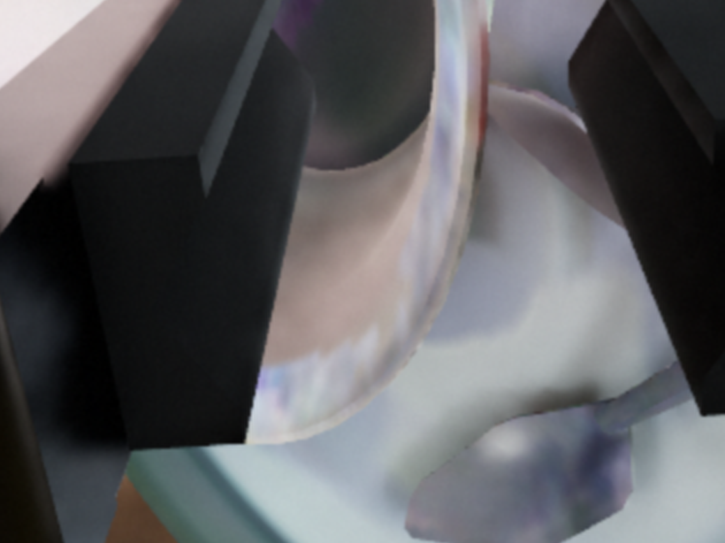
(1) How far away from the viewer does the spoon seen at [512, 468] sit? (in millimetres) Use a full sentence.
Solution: The distance between the lens and the spoon seen at [512, 468] is 216 millimetres.
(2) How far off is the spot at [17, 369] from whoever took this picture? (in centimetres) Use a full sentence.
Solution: Measured from the camera, the spot at [17, 369] is 5.7 centimetres away.
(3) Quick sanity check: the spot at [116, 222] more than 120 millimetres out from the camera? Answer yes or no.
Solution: no
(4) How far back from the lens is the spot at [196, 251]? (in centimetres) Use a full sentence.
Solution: In camera coordinates, the spot at [196, 251] has a depth of 8.1 centimetres.
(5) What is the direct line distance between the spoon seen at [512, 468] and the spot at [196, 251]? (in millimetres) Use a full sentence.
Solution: The real-world distance between the spoon seen at [512, 468] and the spot at [196, 251] is approximately 146 millimetres.
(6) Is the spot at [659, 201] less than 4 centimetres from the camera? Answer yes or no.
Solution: no
